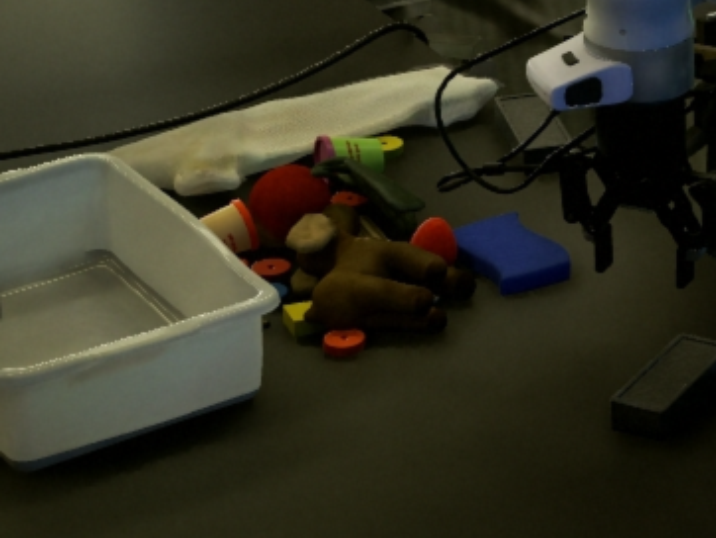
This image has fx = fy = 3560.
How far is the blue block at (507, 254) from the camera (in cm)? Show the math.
True span ≈ 8.3 cm
Edges: (464, 265), (555, 242)
Apparent span = √((555 − 464)² + (265 − 242)²) = 94 px
Depth = focal length × true span ÷ apparent span = 3560 × 8.3 ÷ 94 = 314.3 cm
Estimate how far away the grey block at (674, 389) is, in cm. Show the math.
True span ≈ 5.8 cm
Edges: (648, 364), (696, 411)
Apparent span = √((696 − 648)² + (411 − 364)²) = 67 px
Depth = focal length × true span ÷ apparent span = 3560 × 5.8 ÷ 67 = 308.2 cm
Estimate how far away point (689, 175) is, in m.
2.887
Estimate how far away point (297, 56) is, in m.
3.619
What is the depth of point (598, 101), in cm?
282.9
